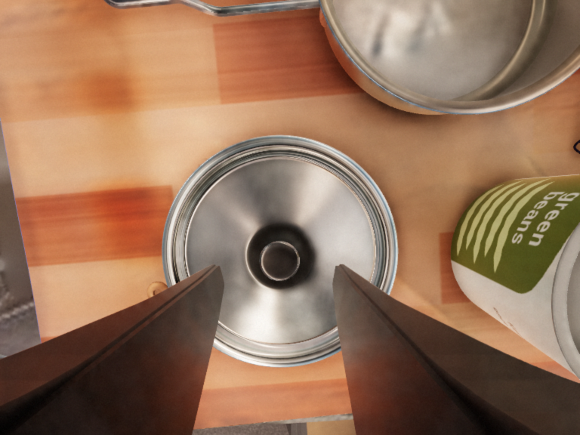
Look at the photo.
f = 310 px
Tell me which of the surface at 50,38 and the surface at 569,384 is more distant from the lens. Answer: The surface at 50,38
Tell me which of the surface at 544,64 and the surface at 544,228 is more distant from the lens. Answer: The surface at 544,64
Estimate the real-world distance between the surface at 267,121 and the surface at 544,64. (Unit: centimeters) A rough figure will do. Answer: 10 centimetres
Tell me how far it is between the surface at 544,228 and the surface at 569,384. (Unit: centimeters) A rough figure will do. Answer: 7 centimetres
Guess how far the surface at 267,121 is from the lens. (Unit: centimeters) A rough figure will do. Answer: 12 centimetres
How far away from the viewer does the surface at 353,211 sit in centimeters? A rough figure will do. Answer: 13 centimetres
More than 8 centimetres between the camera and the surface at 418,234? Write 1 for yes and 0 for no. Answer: 1
